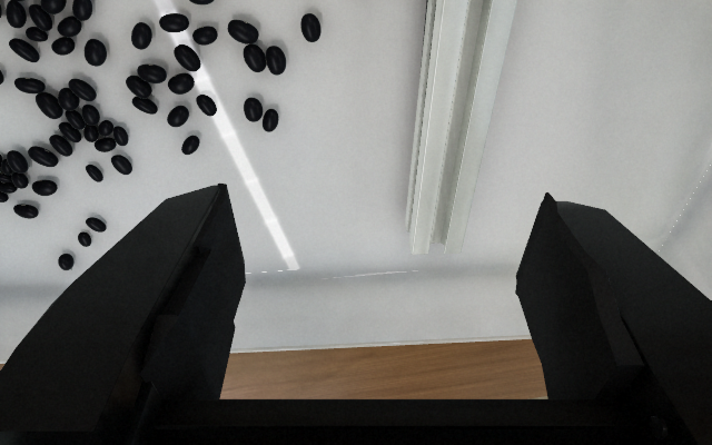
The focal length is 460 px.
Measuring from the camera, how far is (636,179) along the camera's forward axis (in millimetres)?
190

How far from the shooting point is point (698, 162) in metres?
0.185

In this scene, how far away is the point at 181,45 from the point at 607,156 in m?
0.161

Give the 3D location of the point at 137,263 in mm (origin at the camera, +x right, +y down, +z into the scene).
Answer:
(-30, 5, 62)

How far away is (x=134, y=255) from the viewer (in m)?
0.063

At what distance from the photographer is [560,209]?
7.9 centimetres

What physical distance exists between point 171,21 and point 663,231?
0.219 meters

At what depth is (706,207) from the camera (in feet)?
0.631

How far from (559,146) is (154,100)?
0.492 feet

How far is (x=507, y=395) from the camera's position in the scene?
0.312 m

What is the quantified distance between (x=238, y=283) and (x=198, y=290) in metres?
0.024

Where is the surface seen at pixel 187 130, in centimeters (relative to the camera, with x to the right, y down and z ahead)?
(-6.1, -3.3, 16.6)

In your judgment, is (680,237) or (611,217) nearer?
(611,217)

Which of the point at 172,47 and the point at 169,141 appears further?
the point at 169,141

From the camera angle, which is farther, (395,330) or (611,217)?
(395,330)

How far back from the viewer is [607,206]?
0.199 m

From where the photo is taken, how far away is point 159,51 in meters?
0.147
